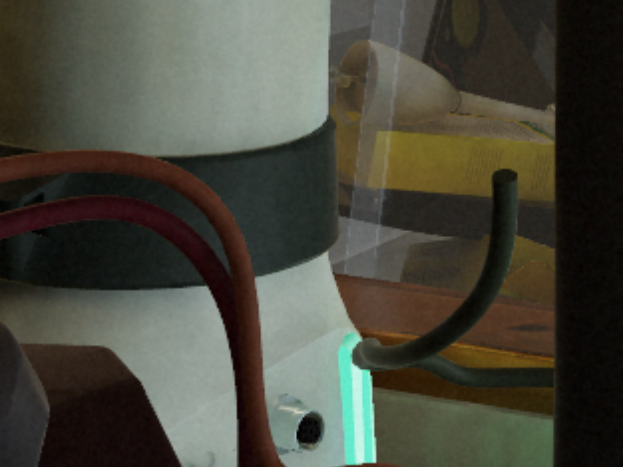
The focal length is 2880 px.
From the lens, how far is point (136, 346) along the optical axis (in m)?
0.799

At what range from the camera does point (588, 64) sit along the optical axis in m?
0.495

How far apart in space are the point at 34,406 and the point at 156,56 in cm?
33.3

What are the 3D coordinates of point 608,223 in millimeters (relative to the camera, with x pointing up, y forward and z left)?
(2, 499, -51)

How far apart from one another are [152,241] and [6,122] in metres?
0.058

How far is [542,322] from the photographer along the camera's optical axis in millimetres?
978

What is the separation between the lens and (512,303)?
3.296ft

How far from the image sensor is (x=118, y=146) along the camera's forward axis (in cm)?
81.2

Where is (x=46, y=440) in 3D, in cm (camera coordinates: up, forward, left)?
(-3.7, 50.8, 4.7)

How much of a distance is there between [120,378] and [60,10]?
0.291 m

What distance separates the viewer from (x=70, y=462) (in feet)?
1.658

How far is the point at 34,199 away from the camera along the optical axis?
0.806 meters

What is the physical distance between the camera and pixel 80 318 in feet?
2.628

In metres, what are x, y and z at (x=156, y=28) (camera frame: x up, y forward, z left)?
(0.057, 0.805, 0.043)

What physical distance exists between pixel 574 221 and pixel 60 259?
1.059ft

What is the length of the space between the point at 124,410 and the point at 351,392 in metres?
0.330

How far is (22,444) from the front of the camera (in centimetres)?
48.0
